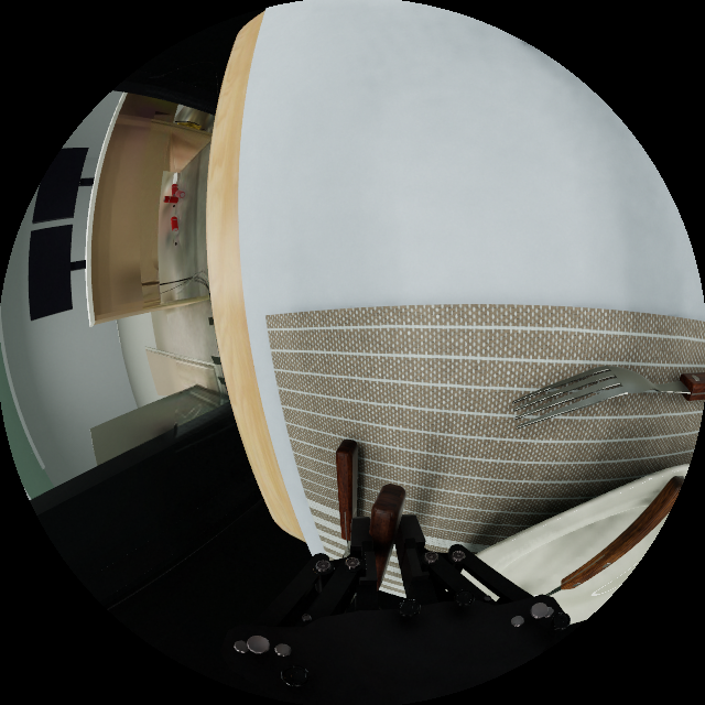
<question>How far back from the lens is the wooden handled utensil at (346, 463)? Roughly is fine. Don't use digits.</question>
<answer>thirteen centimetres</answer>
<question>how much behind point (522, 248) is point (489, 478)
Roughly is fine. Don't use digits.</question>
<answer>three centimetres</answer>
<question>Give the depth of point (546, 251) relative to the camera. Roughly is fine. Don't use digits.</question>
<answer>seven centimetres</answer>
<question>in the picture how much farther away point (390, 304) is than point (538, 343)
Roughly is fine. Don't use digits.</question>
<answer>three centimetres</answer>
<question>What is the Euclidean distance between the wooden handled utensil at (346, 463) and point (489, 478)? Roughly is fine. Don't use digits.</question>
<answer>eight centimetres</answer>
